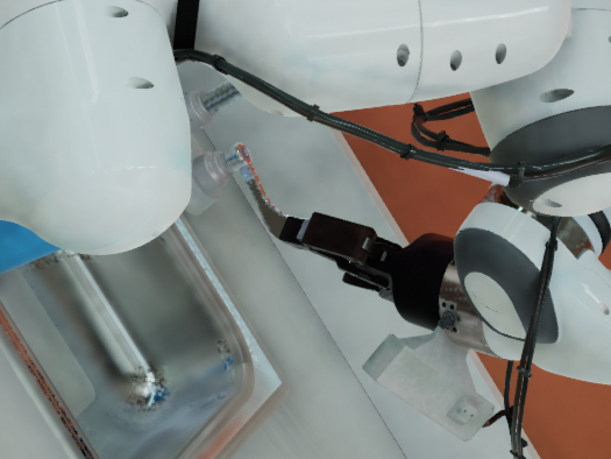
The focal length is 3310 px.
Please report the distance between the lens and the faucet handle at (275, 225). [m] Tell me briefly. 2.77 meters, roughly.
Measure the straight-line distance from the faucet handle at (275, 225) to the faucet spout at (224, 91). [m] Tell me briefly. Roughly 0.12 meters in a straight line.
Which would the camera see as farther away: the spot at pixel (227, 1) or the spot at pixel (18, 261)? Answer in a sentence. The spot at pixel (18, 261) is the farther one.
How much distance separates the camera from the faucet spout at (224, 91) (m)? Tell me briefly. Depth: 2.76 meters.
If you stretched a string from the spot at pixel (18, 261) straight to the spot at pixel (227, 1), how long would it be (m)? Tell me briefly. Around 0.80 meters.
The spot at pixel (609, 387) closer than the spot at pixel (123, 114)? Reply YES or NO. NO.
